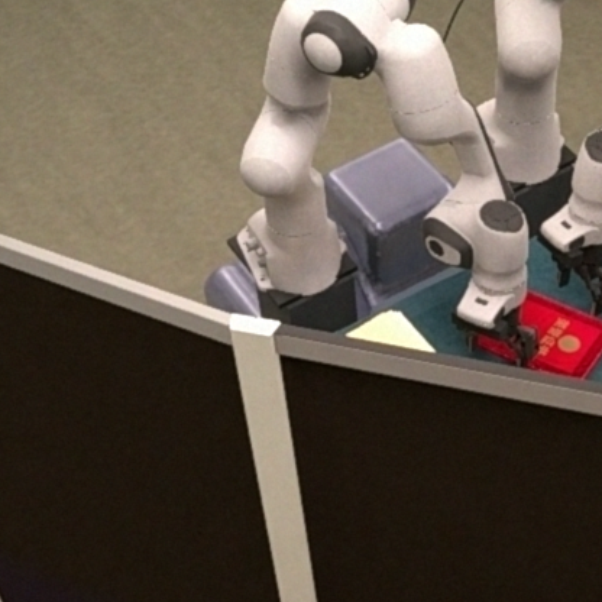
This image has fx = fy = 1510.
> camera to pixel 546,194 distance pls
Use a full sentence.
Pixel 546,194 has a depth from the camera of 2.96 m.
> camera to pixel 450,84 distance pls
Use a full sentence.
Pixel 450,84 has a depth from the camera of 2.30 m.
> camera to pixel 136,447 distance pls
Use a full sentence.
Pixel 136,447 has a depth from the camera of 1.69 m.
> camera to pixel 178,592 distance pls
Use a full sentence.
Pixel 178,592 has a depth from the camera of 1.92 m.
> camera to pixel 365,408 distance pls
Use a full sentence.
Pixel 365,408 has a depth from the camera of 1.46 m.
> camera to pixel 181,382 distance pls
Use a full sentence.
Pixel 181,382 has a depth from the camera of 1.53 m.
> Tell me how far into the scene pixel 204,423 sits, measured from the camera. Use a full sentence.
Pixel 204,423 lies at roughly 1.57 m from the camera.
